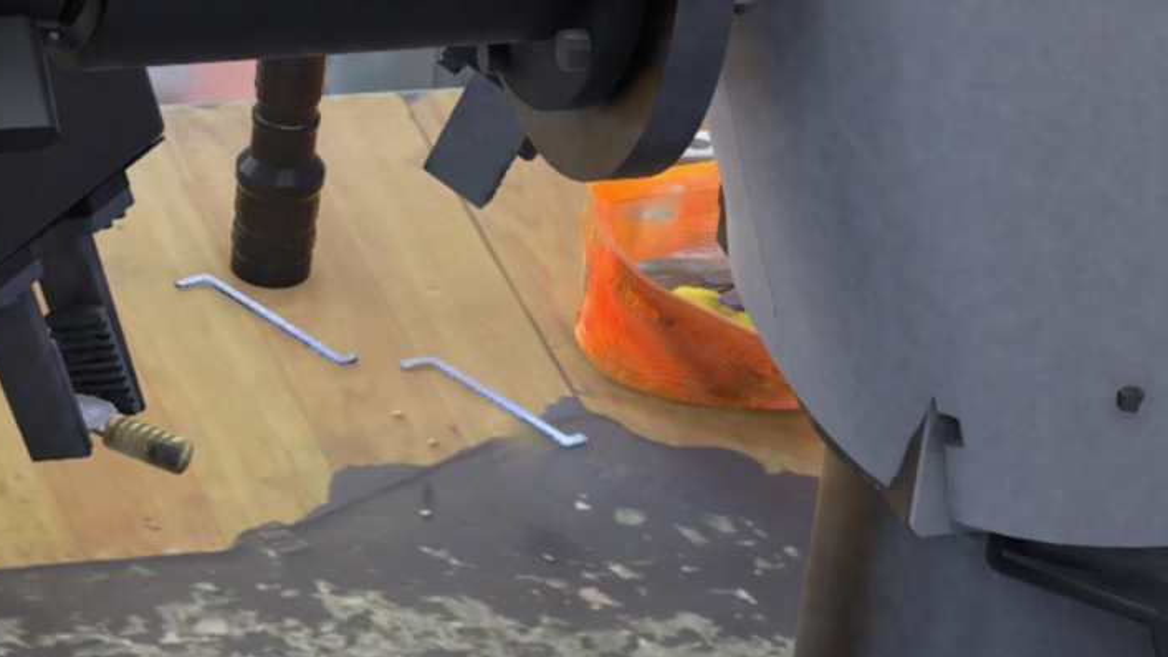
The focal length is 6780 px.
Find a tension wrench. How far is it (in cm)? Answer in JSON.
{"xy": [556, 434], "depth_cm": 241.8}
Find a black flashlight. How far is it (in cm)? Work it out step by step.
Location: (298, 176)
Edges: (235, 168), (325, 173)
Size in pixels = sqrt((325 - 235)^2 + (173 - 168)^2) = 90 px
True size ≈ 3.3 cm
Distance = focal length * true size / size in pixels = 6780 * 3.3 / 90 = 248.6 cm
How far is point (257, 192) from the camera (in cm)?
246.6
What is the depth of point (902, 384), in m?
1.745
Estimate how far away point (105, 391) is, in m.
2.248
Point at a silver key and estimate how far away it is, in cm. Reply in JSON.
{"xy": [133, 431], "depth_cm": 222.6}
